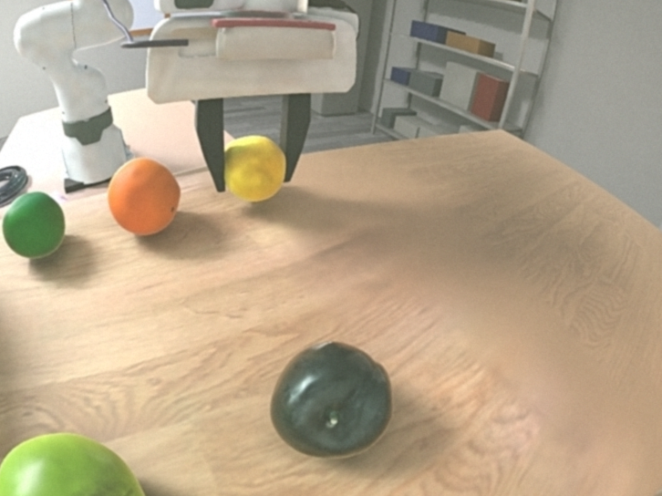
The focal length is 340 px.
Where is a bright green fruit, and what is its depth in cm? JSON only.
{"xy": [78, 482], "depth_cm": 8.1}
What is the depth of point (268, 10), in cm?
22.4
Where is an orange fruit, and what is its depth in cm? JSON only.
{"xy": [132, 203], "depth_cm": 26.5}
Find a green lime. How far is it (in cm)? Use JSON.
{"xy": [35, 235], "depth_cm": 23.0}
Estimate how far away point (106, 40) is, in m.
0.529
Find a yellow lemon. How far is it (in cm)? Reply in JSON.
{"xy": [253, 174], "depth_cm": 31.3}
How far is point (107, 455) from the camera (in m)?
0.107
